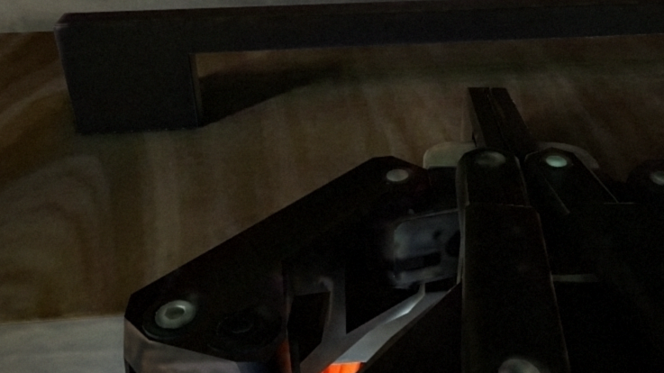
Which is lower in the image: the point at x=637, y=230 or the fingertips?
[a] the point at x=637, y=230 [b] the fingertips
a
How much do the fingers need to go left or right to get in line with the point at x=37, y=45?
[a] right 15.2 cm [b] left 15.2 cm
b
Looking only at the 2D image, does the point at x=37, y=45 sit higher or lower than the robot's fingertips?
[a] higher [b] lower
a
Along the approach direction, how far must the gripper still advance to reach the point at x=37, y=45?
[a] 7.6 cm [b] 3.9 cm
a
